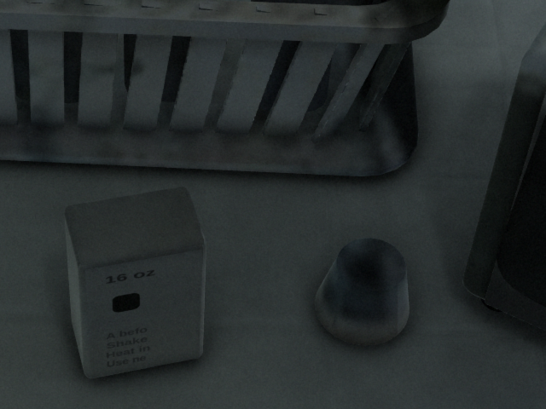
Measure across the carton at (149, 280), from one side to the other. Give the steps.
Physical size ≈ 7.2 cm
Edges: (69, 293), (205, 271)
Size in the image = √((205 − 69)² + (293 − 271)²) = 138 px
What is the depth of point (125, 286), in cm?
75.1
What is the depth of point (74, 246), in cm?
74.1
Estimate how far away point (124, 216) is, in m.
0.753
